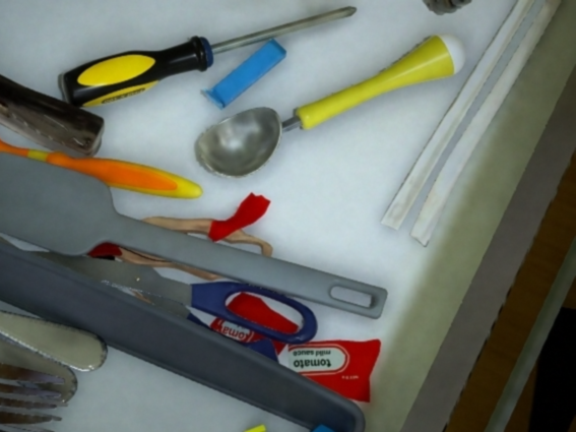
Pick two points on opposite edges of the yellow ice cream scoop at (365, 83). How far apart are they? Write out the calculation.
Real size ≈ 17.7 cm
Edge pixels: (205, 163), (458, 38)
Apparent size = √((458 - 205)² + (163 - 38)²) = 282 px
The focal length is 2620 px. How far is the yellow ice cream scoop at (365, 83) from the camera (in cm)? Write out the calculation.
Depth = focal length · real size / apparent size = 2620 · 17.7 / 282 = 164.4 cm
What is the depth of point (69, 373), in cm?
157.3
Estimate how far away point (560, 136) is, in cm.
148.2
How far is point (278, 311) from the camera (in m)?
1.60
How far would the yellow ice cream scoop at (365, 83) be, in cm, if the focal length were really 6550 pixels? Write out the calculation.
Depth = focal length · real size / apparent size = 6550 · 17.7 / 282 = 411.1 cm
